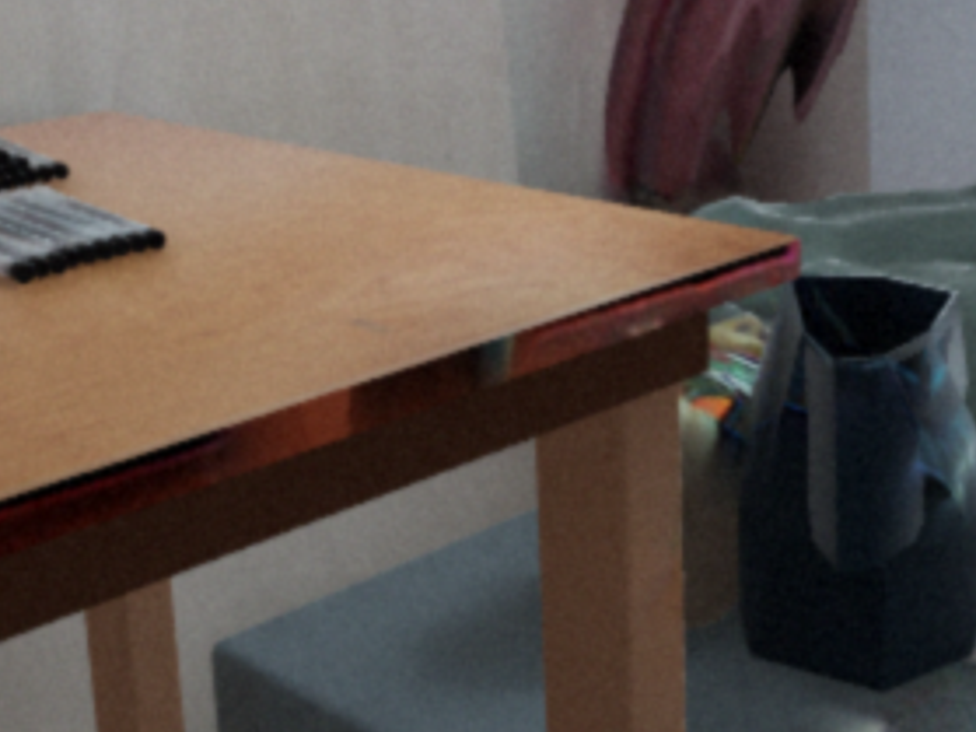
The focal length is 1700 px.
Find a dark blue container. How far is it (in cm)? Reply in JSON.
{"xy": [855, 457], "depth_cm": 108.3}
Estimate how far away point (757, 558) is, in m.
1.230
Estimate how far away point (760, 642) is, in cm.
124.3
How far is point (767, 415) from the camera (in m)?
1.244
